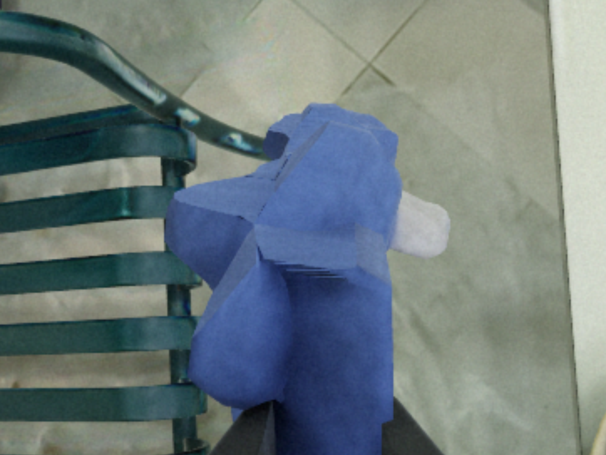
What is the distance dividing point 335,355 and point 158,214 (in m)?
0.598

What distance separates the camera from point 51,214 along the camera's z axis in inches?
27.79

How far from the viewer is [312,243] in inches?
4.03

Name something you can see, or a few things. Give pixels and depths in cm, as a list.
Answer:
- blue cloth (340, 189): 11.2 cm

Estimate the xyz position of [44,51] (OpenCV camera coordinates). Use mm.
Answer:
(-201, -138, 554)

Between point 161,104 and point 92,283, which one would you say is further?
point 161,104

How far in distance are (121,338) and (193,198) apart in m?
0.574

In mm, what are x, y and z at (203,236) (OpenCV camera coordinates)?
(-16, 1, 113)

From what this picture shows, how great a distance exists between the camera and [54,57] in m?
0.565

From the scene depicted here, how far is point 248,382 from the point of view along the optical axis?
100 millimetres

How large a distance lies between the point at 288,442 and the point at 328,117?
0.436 feet

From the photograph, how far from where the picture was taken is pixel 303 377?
4.15 inches

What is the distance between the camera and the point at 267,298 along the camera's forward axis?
0.102 meters

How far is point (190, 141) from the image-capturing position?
0.711 metres

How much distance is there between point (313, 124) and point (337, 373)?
0.131 metres

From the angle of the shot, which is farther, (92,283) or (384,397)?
(92,283)

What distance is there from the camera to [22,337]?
708mm

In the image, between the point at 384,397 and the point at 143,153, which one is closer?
the point at 384,397
